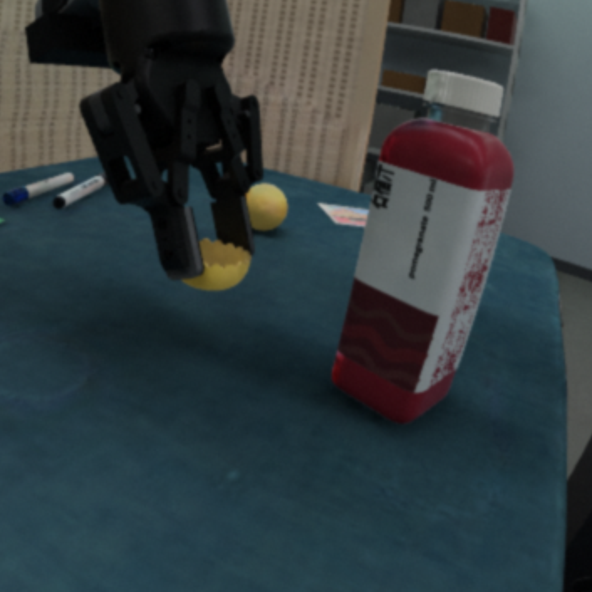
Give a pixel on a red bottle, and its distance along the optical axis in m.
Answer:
(396, 289), 0.267 m

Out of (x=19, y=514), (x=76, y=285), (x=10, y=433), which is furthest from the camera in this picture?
(x=76, y=285)

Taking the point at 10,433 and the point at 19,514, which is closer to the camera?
the point at 19,514

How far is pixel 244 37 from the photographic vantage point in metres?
0.938

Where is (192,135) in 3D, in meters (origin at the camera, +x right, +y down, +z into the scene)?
(-0.054, -0.084, 0.266)

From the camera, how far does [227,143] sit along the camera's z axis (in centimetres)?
29.8

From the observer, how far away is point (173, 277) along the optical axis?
282 mm

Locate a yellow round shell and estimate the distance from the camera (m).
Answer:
(218, 255), 0.324 m

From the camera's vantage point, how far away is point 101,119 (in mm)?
232

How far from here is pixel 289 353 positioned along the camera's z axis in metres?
0.342

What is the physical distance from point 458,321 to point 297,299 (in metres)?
0.171

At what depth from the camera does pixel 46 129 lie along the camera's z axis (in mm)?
937

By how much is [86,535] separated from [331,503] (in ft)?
0.344

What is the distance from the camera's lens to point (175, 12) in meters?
0.242

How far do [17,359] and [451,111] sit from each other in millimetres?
266

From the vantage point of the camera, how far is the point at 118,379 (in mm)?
278

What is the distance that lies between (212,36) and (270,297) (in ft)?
0.700

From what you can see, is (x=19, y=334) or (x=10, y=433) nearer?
(x=10, y=433)

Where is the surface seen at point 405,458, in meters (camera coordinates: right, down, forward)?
(0.057, 0.083, 0.261)
